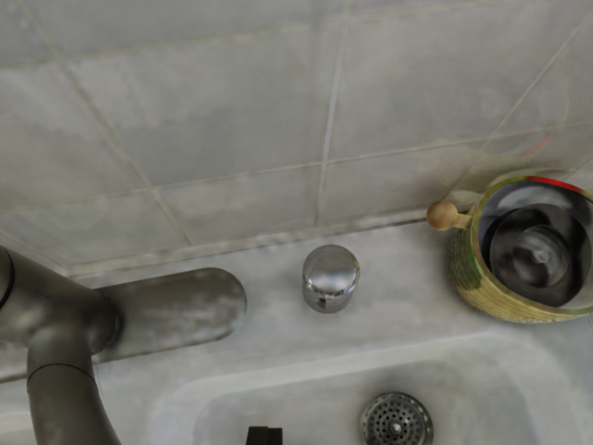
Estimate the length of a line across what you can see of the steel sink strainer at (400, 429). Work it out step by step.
Physical size ≈ 8.3 cm
Opposite edges: (359, 429), (433, 429)
Size in the image = 433 − 359 = 74 px
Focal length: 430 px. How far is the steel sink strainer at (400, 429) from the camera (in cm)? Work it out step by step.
Depth = focal length × physical size / size in the image = 430 × 8.3 / 74 = 48.2 cm
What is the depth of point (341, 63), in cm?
19.5
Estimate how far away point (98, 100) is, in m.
0.191
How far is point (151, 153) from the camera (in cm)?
23.6
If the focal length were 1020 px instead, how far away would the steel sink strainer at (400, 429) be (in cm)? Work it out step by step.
Depth = focal length × physical size / size in the image = 1020 × 8.3 / 74 = 114.4 cm
